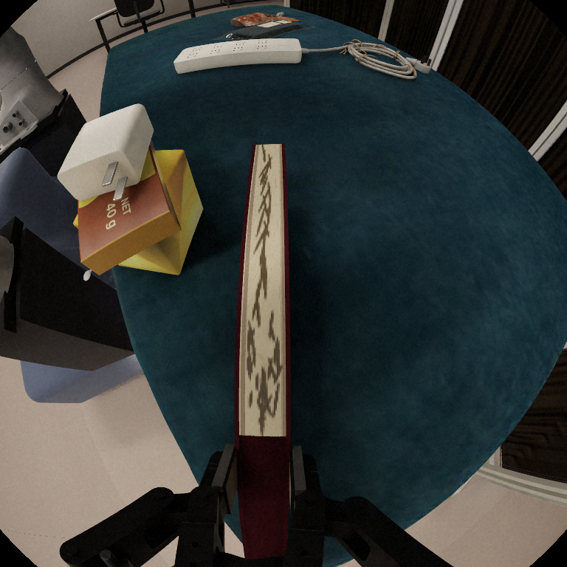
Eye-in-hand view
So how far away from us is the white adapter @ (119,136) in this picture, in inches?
Roughly 4.1 in.
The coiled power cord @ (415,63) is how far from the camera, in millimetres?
I'd estimate 369 mm.
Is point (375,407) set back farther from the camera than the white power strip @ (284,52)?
No.
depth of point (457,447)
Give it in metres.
Estimated at 0.153 m.
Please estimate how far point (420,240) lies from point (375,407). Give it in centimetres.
I'd say 15.5 cm.
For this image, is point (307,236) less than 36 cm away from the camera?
Yes.
